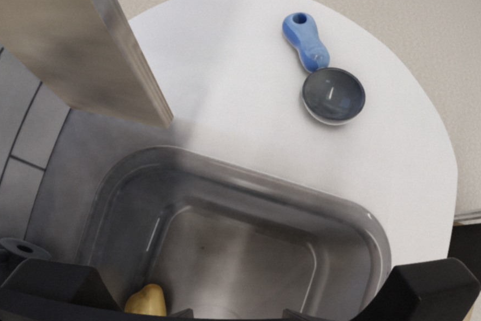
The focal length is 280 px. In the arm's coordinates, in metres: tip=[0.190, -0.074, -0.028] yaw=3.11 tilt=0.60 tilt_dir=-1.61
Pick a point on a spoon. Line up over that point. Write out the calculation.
Spoon: at (342, 91)
Going straight down, the gripper lands at: (237, 297)
Gap right in the picture ≈ 0.063 m
Gap up in the picture ≈ 0.129 m
Picture right, in the arm's axes = (cos(yaw), sin(yaw)) = (cos(3.11), sin(3.11)) = (-1.000, 0.032)
Picture up, in the arm's axes = (-sin(yaw), cos(yaw)) = (-0.032, -1.000)
Move = gap right × picture right + gap up × picture up = 0.063 × (-1.000, 0.032) + 0.129 × (-0.032, -1.000) = (-0.067, -0.127) m
Target = tip + move = (0.190, -0.074) + (-0.067, -0.127) = (0.123, -0.201) m
Length of the move = √((-0.067)² + (-0.127)²) = 0.144 m
Lined up before moving (within 0.02 m)? 0.144 ≥ 0.02, so no
